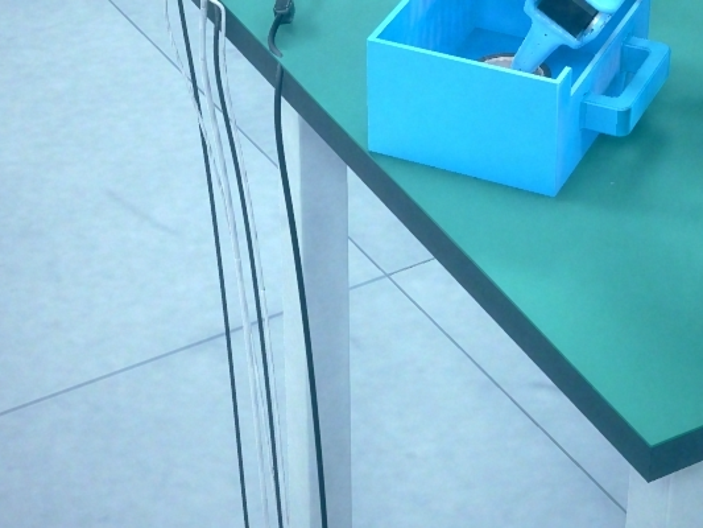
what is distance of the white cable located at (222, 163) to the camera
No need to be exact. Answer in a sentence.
Relative to the camera, the white cable located at (222, 163) sits at a depth of 1.6 m.
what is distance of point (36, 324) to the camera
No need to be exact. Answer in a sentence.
Relative to the camera, point (36, 324) sits at a depth of 2.5 m.
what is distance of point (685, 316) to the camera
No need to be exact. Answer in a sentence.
Relative to the camera, point (685, 316) sits at a depth of 1.2 m.
